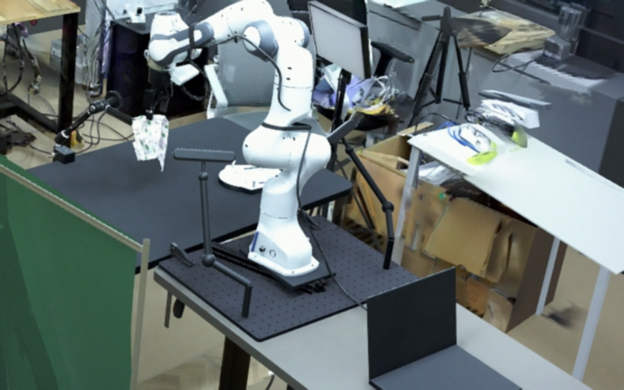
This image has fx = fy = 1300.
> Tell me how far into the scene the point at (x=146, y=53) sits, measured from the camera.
13.5 ft.
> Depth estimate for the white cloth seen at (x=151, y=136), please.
13.6 ft.
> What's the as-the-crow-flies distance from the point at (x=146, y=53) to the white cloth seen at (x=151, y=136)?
0.9 ft.
